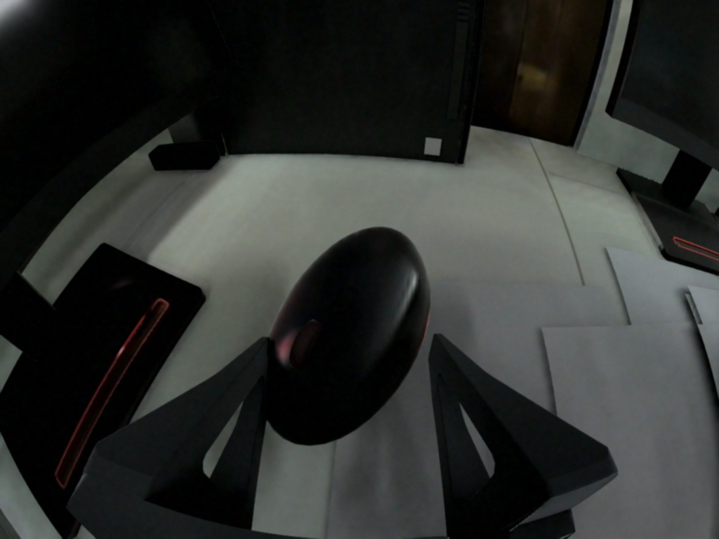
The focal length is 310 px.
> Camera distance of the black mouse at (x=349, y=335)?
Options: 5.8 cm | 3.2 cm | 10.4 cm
10.4 cm
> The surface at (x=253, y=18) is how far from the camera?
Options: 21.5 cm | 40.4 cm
21.5 cm
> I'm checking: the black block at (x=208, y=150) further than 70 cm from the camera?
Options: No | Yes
No
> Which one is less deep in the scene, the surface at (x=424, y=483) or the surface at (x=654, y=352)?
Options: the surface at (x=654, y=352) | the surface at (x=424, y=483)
the surface at (x=424, y=483)
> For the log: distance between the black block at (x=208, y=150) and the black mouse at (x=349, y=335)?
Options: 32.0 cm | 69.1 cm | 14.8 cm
32.0 cm
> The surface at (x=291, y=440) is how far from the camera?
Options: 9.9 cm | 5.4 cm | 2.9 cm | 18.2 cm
9.9 cm
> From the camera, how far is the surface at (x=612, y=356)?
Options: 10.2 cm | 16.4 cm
16.4 cm
